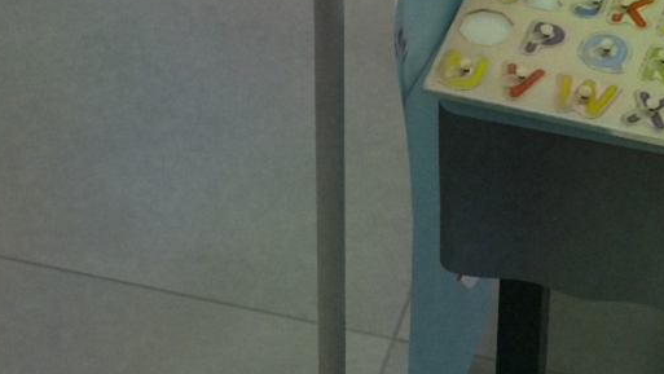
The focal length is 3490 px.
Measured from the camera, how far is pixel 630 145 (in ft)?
9.02

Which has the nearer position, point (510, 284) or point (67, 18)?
point (510, 284)

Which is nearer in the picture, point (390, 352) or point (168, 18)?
point (390, 352)

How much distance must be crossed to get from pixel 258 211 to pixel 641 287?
892 mm

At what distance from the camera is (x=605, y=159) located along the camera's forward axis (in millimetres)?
2768

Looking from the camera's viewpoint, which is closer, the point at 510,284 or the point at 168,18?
the point at 510,284

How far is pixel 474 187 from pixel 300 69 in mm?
1037

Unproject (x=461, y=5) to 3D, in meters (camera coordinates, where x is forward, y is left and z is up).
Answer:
(2.822, -0.105, 0.147)

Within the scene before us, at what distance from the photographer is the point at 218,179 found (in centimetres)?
373.1

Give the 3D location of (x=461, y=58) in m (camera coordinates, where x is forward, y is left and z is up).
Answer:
(2.777, -0.103, 0.102)

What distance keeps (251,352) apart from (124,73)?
0.44 meters

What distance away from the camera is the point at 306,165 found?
3.75m

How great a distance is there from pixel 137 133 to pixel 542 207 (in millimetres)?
1025

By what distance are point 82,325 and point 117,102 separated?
32.7cm

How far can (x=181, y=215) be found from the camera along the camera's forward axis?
3.69 m

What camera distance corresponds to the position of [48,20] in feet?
12.82

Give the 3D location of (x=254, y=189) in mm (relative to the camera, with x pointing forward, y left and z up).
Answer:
(3720, 83, -3)

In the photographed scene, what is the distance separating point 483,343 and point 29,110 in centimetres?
59.3

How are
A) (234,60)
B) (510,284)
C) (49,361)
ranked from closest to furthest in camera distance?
(510,284) → (49,361) → (234,60)

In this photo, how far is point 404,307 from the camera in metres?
3.60

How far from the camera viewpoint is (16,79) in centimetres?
384.0

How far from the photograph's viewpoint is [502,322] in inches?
118.19

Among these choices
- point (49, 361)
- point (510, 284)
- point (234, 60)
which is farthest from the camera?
point (234, 60)
